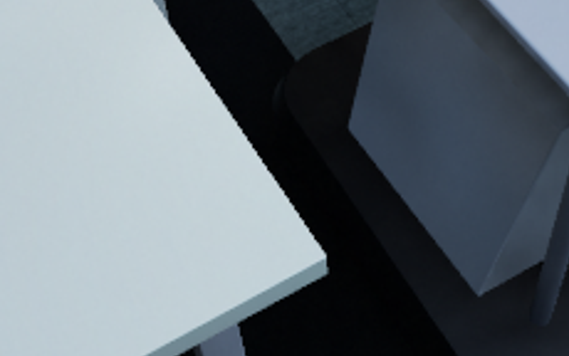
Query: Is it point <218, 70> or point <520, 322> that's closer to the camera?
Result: point <520, 322>
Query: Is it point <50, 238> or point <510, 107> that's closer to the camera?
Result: point <50, 238>
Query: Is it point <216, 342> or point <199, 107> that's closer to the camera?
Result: point <199, 107>
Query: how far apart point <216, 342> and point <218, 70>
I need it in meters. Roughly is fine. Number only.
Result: 0.88
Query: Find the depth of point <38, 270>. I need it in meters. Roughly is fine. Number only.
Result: 0.74
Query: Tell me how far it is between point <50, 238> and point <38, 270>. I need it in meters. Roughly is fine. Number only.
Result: 0.03
